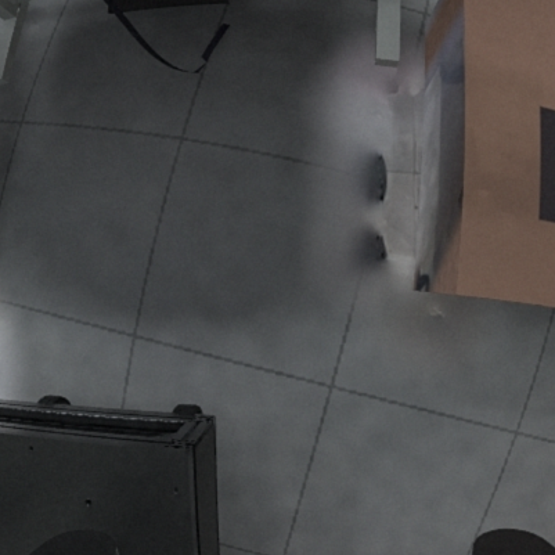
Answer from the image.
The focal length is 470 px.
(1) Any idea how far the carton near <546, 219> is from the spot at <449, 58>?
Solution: 34.5 centimetres
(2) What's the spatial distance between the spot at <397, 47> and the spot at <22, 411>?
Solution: 105.6 centimetres
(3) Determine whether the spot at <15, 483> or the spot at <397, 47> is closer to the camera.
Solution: the spot at <15, 483>
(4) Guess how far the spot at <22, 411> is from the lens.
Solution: 75.8 centimetres
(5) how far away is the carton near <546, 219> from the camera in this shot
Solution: 65.1 centimetres
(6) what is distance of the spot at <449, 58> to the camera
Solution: 76.6 centimetres
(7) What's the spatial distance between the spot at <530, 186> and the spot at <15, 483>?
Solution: 93.1 centimetres
